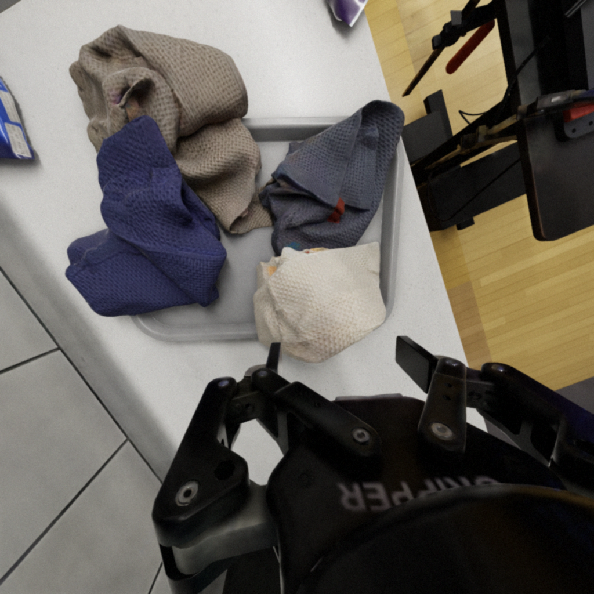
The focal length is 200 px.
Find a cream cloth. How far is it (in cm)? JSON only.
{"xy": [319, 289], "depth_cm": 23.9}
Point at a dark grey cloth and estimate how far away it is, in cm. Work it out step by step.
Pixel: (315, 203)
Opposite edges: (288, 151), (378, 205)
Span in pixels = √((378 - 288)² + (205 - 151)²) = 105 px
Real span ≈ 14.1 cm
Depth = focal length × real span / span in pixels = 200 × 14.1 / 105 = 26.9 cm
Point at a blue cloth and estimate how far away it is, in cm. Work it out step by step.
Pixel: (155, 218)
Opposite edges: (66, 277), (197, 196)
Span in pixels = √((197 - 66)² + (277 - 196)²) = 154 px
Real span ≈ 19.8 cm
Depth = focal length × real span / span in pixels = 200 × 19.8 / 154 = 25.7 cm
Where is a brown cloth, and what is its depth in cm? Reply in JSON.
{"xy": [165, 73], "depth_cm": 20.7}
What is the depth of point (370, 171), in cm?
26.3
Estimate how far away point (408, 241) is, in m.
0.32
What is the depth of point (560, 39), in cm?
29.0
